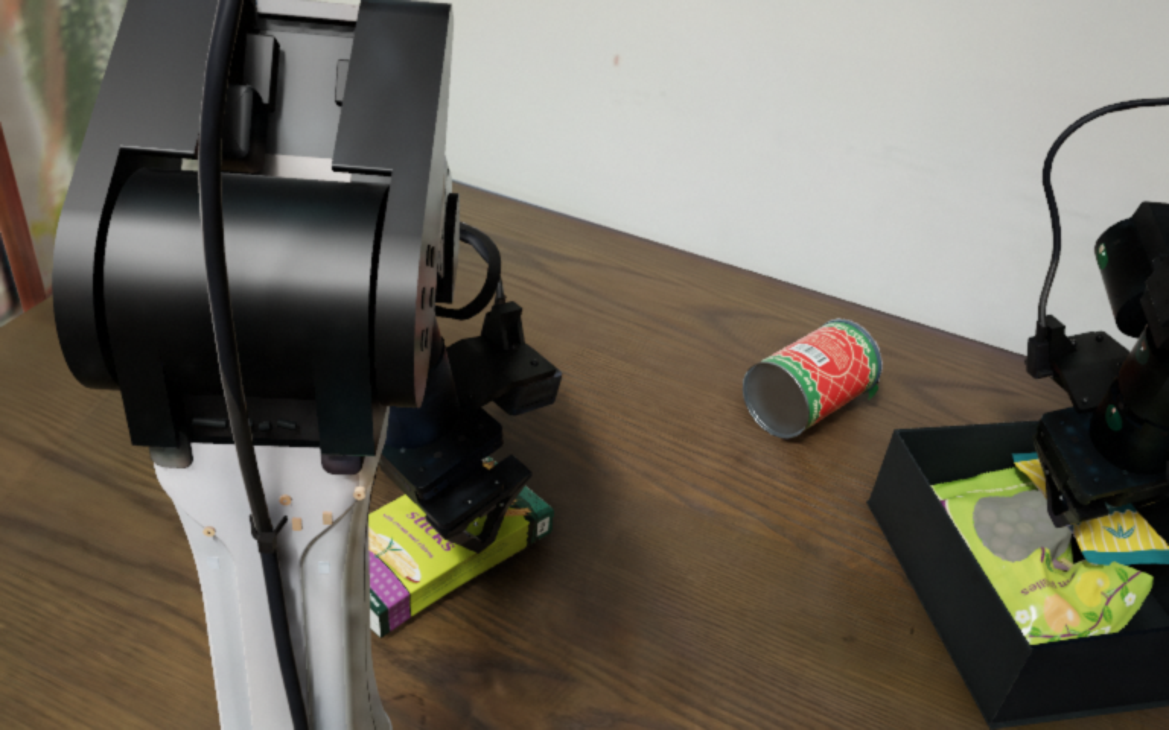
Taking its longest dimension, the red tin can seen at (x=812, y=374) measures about 0.121 metres.
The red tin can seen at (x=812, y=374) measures 0.065 metres across.
